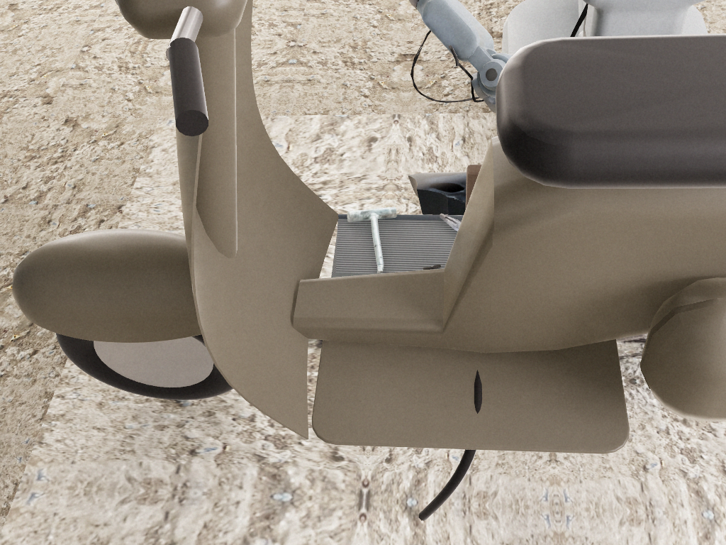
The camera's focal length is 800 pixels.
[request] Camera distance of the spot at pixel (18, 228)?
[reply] 231cm
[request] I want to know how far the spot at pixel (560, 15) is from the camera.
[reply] 232cm
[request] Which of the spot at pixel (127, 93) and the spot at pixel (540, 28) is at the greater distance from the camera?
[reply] the spot at pixel (127, 93)
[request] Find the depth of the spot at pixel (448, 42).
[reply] 171cm
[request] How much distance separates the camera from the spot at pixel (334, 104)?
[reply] 257cm
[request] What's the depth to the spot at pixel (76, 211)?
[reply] 234cm
